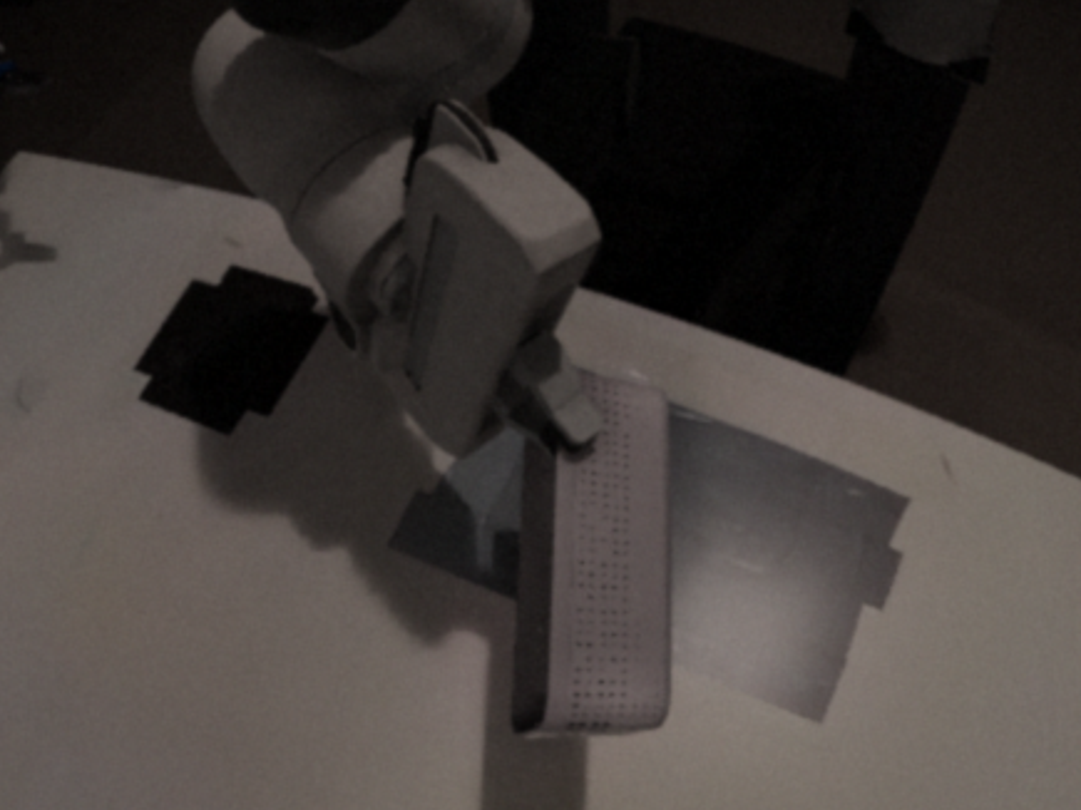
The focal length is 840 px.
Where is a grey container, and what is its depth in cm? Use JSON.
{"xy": [627, 463], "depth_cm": 37.5}
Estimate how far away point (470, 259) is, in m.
0.317
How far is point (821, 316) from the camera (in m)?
1.230
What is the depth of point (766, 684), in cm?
48.8
